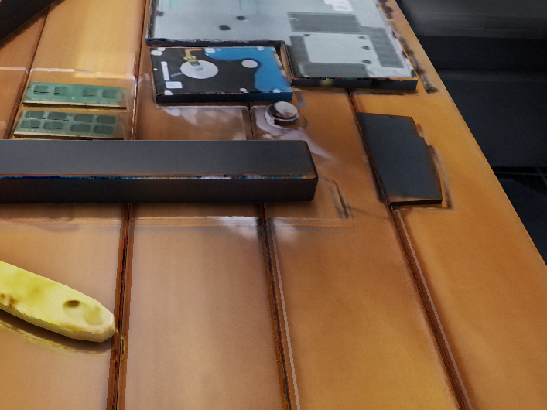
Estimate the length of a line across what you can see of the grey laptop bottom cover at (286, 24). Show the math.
Real size ≈ 20.9 cm
Opposite edges: (147, 18), (392, 29)
Size in pixels = sqrt((392 - 147)^2 + (29 - 18)^2) = 245 px
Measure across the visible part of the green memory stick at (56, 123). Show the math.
Real size ≈ 6.8 cm
Opposite edges: (18, 122), (122, 127)
Size in pixels = sqrt((122 - 18)^2 + (127 - 122)^2) = 104 px
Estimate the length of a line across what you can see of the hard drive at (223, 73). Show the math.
Real size ≈ 10.0 cm
Opposite edges: (151, 75), (285, 73)
Size in pixels = sqrt((285 - 151)^2 + (75 - 73)^2) = 134 px
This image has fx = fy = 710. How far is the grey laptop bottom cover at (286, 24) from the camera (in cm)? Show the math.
Distance = focal length * real size / size in pixels = 710 * 20.9 / 245 = 60.6 cm
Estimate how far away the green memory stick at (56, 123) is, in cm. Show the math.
Distance = focal length * real size / size in pixels = 710 * 6.8 / 104 = 46.4 cm
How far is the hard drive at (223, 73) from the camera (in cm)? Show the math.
Distance = focal length * real size / size in pixels = 710 * 10.0 / 134 = 53.0 cm
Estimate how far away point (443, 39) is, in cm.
157.8
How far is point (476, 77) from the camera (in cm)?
164.1
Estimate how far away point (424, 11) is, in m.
1.585
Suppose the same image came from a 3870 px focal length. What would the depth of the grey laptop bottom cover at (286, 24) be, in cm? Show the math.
Distance = focal length * real size / size in pixels = 3870 * 20.9 / 245 = 330.1 cm
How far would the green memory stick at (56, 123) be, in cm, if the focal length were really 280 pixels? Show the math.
Distance = focal length * real size / size in pixels = 280 * 6.8 / 104 = 18.3 cm
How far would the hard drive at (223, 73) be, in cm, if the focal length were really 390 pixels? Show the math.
Distance = focal length * real size / size in pixels = 390 * 10.0 / 134 = 29.1 cm
